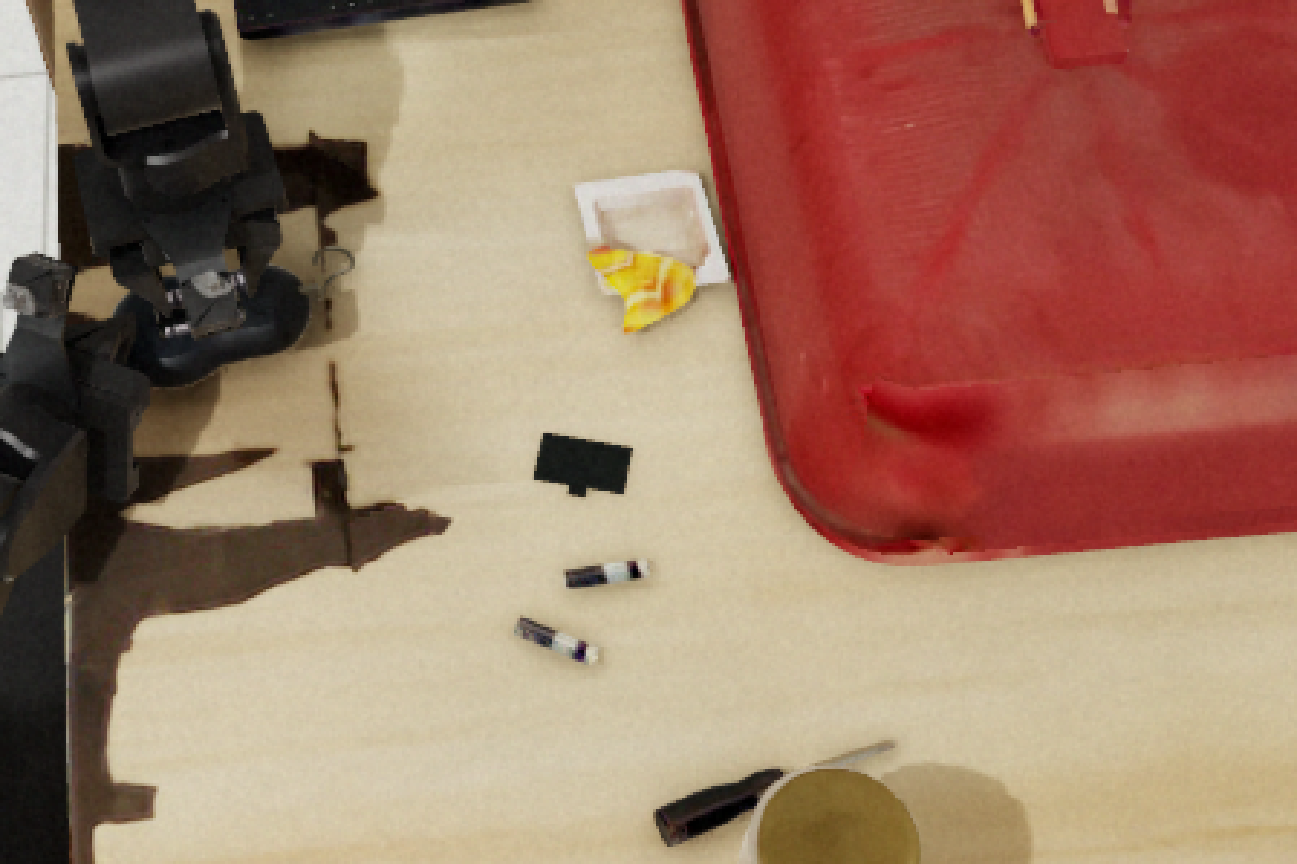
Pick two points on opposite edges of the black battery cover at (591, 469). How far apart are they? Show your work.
Actual size ≈ 4.8 cm
Edge pixels: (537, 460), (626, 475)
Size in the image = √((626 - 537)² + (475 - 460)²) = 90 px
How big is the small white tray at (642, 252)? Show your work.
Actual size ≈ 7.4 cm
Edge pixels: (589, 262), (713, 223)
Size in the image = √((713 - 589)² + (262 - 223)²) = 130 px
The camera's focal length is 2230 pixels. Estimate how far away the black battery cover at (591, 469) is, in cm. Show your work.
Depth = focal length · actual size / size in the image = 2230 · 4.8 / 90 = 118.9 cm
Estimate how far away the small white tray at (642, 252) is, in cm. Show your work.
Depth = focal length · actual size / size in the image = 2230 · 7.4 / 130 = 126.9 cm
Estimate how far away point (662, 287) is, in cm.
122.4
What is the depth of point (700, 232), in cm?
125.8
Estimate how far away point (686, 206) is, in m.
1.27
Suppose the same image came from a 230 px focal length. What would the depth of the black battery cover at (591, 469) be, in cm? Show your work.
Depth = focal length · actual size / size in the image = 230 · 4.8 / 90 = 12.3 cm
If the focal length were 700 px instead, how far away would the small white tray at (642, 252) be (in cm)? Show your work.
Depth = focal length · actual size / size in the image = 700 · 7.4 / 130 = 39.8 cm
